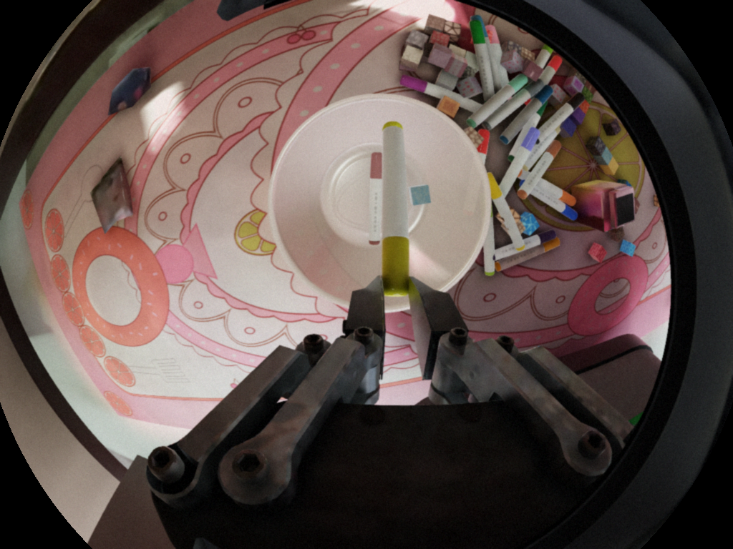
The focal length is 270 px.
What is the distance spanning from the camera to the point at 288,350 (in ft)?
0.176

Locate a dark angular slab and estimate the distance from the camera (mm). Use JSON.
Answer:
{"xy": [130, 88], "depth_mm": 206}

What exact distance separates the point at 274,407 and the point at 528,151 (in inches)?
12.92

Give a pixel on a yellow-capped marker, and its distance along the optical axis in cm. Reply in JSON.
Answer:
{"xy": [510, 224], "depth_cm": 27.9}

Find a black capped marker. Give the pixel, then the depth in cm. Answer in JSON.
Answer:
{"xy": [577, 102], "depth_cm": 20.5}

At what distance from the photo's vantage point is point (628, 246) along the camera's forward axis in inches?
11.15

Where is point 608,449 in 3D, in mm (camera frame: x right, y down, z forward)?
(40, 29, 24)

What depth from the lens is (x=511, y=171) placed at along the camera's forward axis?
0.854 feet

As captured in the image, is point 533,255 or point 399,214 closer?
point 399,214

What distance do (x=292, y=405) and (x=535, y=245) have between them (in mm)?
350

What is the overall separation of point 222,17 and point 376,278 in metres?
0.118

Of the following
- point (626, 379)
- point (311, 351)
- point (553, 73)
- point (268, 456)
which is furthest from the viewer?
point (626, 379)

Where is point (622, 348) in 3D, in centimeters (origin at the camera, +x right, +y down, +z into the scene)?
(42.8, 12.4, 28.9)

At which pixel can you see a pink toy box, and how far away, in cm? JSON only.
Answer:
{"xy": [609, 204], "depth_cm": 22.4}

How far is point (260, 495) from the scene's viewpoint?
2.4cm

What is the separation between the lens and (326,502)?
28 millimetres

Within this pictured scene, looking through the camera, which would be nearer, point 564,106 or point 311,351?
point 311,351

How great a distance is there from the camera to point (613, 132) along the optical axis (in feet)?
0.733

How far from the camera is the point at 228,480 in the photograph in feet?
0.082

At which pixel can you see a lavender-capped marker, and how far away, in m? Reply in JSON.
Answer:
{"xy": [510, 174], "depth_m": 0.262}

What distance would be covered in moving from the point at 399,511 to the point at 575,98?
39.6cm

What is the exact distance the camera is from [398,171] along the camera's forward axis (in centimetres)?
13.6
